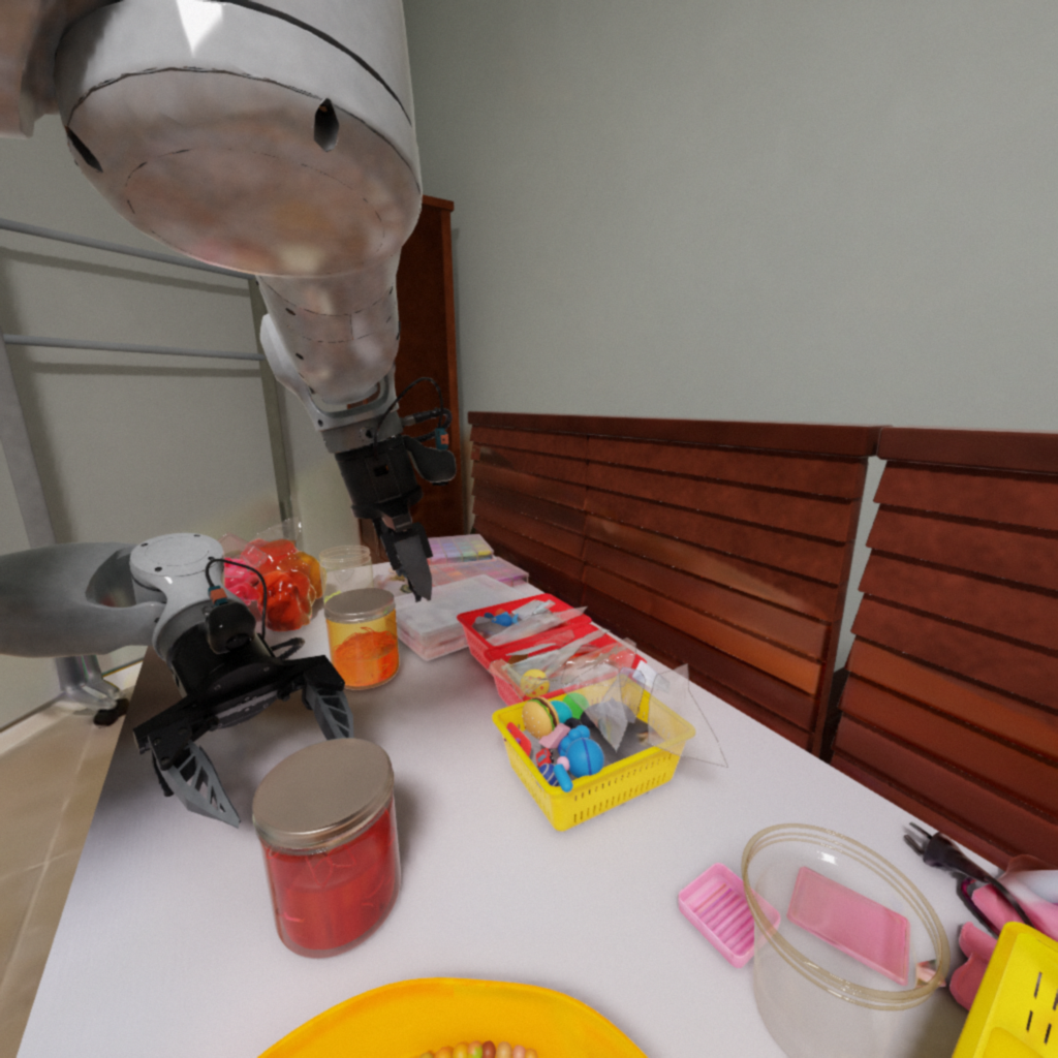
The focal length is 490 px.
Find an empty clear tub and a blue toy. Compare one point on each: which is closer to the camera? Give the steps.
Empty clear tub: at (866, 921), depth: about 28.1 cm
Blue toy: at (582, 755), depth: about 38.5 cm
Compare the depths: 28.1 < 38.5
Answer: empty clear tub
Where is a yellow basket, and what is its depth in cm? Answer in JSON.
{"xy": [561, 806], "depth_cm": 38.3}
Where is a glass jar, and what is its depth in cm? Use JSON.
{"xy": [324, 882], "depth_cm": 29.2}
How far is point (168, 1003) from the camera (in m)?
0.288
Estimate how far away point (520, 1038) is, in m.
0.260
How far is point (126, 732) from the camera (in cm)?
52.6
